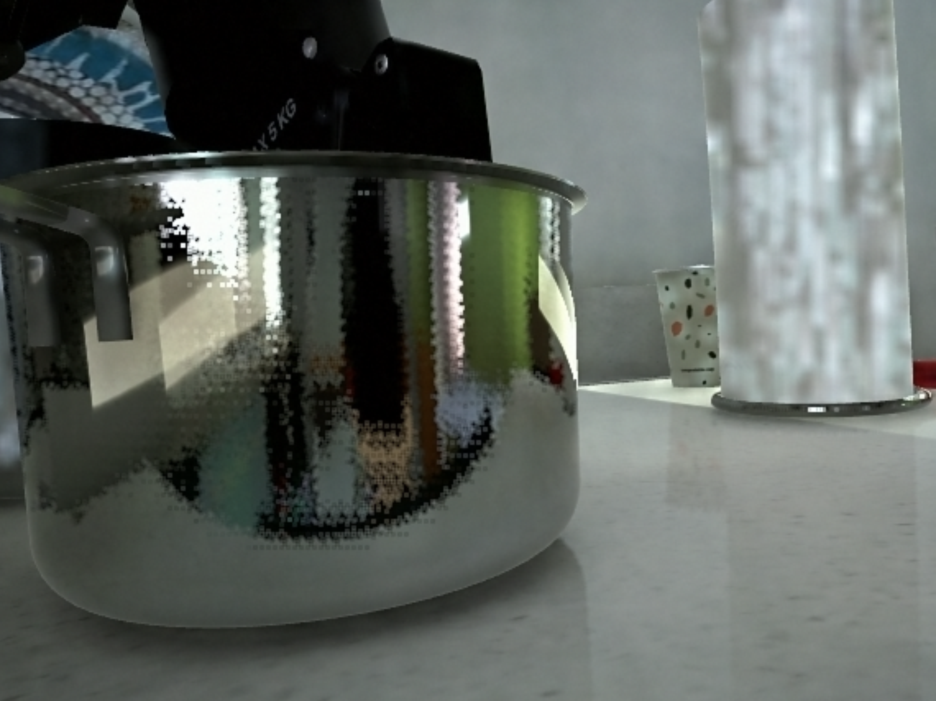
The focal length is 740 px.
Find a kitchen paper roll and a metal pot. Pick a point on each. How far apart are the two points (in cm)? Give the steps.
Kitchen paper roll: pixel (835, 92), depth ~ 45.1 cm
Metal pot: pixel (179, 306), depth ~ 15.3 cm
Gap across the image ~ 29.9 cm
Depth gap = 45.1 - 15.3 = 29.8 cm
Total distance = sqrt(gap across the image**2 + depth gap**2) = sqrt(29.9**2 + 29.8**2) = 42.2 cm
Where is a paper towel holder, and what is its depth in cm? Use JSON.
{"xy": [835, 411], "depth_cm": 44.5}
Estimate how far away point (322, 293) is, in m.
0.156
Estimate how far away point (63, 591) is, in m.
0.173
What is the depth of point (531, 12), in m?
0.769
